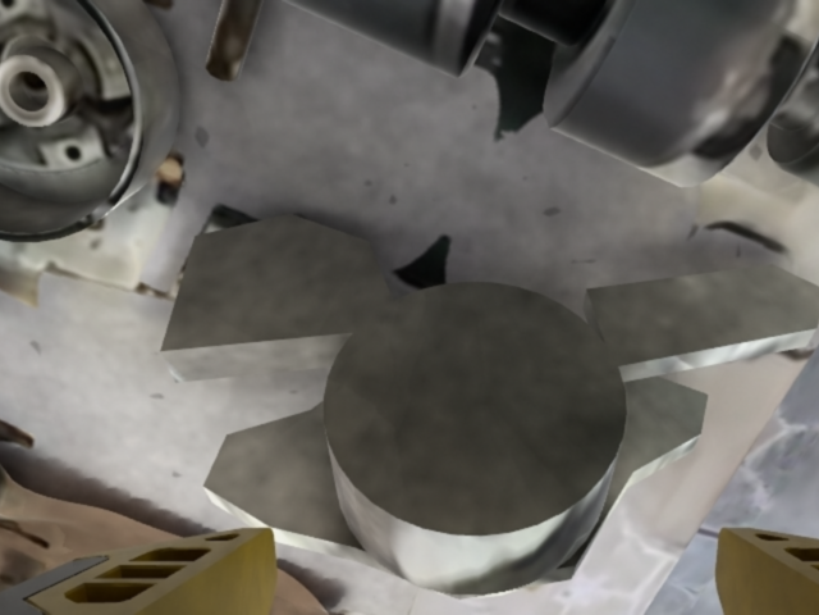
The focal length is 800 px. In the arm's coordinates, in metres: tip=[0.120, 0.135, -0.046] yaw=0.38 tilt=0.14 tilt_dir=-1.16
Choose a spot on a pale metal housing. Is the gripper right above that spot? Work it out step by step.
Pale metal housing: pixel (508, 409)
Where the gripper would land: (496, 543)
Gap right in the picture: about 0.003 m
Gap up in the picture: about 0.018 m
Picture right, in the arm's axes = (cos(yaw), sin(yaw)) = (cos(0.38), sin(0.38)) = (0.929, 0.371)
Picture up, in the arm's axes = (-sin(yaw), cos(yaw)) = (-0.371, 0.929)
Move = gap right * picture right + gap up * picture up = 0.003 * (0.929, 0.371) + 0.018 * (-0.371, 0.929) = (-0.004, 0.018) m
Goal = tip + move = (0.120, 0.135) + (-0.004, 0.018) = (0.116, 0.153) m
Distance to move = sqrt((-0.004)^2 + 0.018^2) = 0.018 m
Lined up (within 0.02 m)? 0.018 < 0.02, so yes
